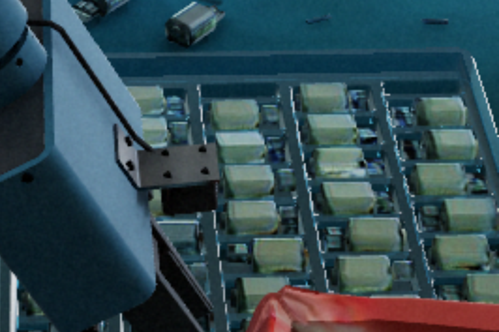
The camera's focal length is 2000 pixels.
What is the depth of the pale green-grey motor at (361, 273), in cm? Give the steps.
Physical span ≈ 4.0 cm
Opposite edges: (330, 275), (414, 271)
Apparent span = sqrt((414 - 330)^2 + (275 - 271)^2) = 84 px
Depth = focal length * physical span / apparent span = 2000 * 4.0 / 84 = 95.2 cm
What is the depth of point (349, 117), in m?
1.070
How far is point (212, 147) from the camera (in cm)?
86.6
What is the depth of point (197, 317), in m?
0.926
